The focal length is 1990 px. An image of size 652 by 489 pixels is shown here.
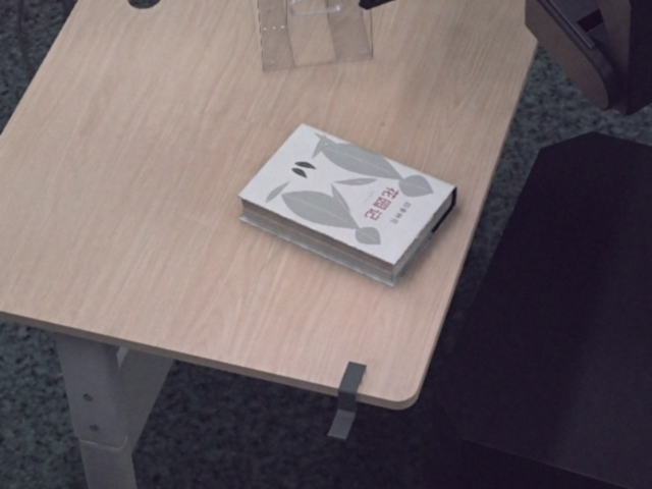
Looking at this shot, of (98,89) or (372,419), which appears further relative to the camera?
(372,419)

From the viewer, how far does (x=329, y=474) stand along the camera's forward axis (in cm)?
288.3

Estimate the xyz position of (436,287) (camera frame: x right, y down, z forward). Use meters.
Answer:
(0.127, 0.050, 2.276)

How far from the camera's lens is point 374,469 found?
2887 millimetres

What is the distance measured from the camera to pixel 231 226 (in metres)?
2.35

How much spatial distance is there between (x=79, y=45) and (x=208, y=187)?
31.0cm

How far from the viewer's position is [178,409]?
116.84 inches

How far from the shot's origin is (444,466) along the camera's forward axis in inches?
107.58

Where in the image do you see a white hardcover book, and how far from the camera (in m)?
(340,188), 2.329 m

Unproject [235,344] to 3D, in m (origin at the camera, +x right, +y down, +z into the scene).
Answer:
(-0.101, 0.113, 2.228)

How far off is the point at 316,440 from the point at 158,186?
2.190 feet

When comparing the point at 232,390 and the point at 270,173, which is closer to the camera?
the point at 270,173

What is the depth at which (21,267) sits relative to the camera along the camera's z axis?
7.587ft

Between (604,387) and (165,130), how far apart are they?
69.4 cm

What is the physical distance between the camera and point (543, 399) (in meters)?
2.65

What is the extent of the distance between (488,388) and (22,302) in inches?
27.50

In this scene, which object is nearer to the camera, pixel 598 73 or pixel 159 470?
pixel 598 73

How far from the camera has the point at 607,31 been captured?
216.7cm
